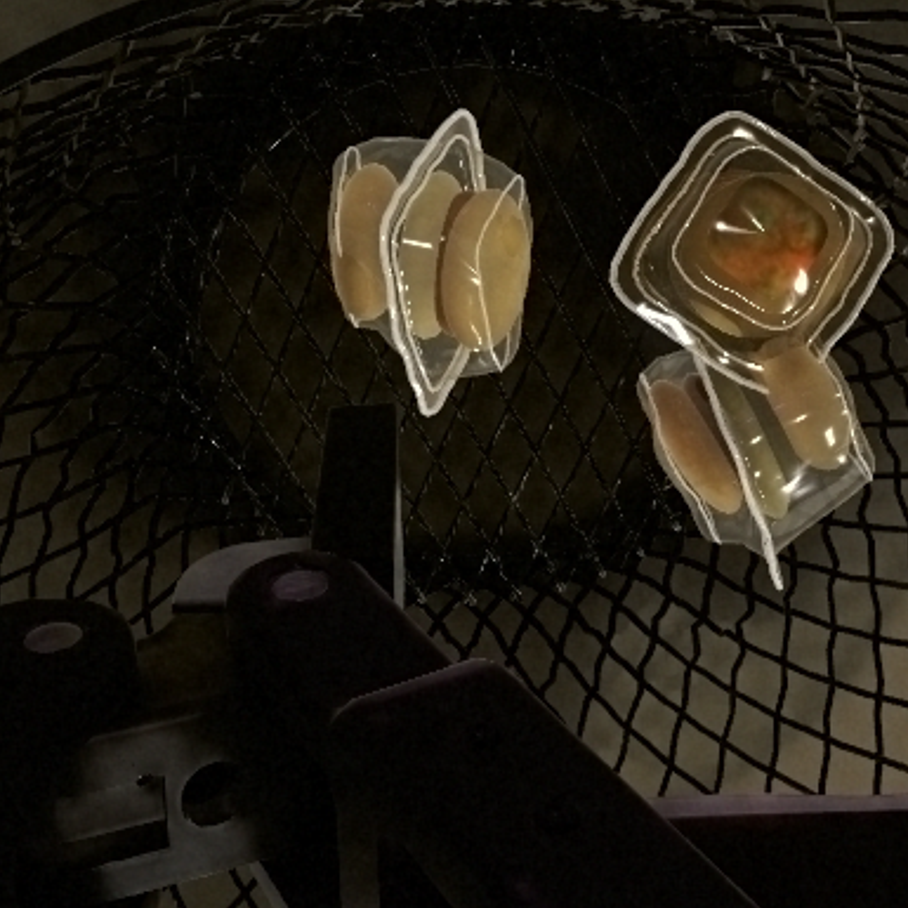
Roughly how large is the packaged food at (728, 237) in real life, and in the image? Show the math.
Actual size ≈ 4.0 cm
Edge pixels: (658, 188), (850, 323)
Size in the image = √((850 - 658)² + (323 - 188)²) = 235 px
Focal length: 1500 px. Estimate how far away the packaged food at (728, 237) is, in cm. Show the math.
Depth = focal length × actual size / size in the image = 1500 × 4.0 / 235 = 25.5 cm
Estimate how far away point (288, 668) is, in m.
0.107
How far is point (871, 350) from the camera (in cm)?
28.1
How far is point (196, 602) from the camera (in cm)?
12.7
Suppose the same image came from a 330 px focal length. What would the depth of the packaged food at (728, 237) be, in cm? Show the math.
Depth = focal length × actual size / size in the image = 330 × 4.0 / 235 = 5.6 cm
